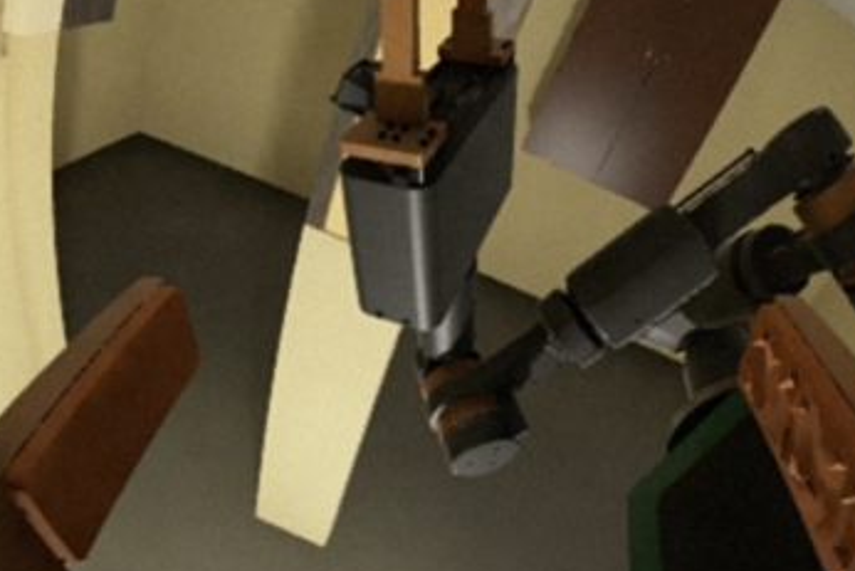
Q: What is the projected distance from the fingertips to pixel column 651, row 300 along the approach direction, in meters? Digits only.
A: 0.237
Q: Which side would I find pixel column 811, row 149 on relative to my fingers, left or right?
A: right
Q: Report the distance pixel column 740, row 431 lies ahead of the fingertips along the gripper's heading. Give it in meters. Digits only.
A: 0.229
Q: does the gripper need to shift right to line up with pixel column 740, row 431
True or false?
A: True.
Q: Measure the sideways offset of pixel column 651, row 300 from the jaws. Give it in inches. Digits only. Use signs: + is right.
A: 3.9
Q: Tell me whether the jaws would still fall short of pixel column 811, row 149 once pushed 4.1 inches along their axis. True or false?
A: True.
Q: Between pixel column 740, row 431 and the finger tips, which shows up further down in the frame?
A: Pixel column 740, row 431.
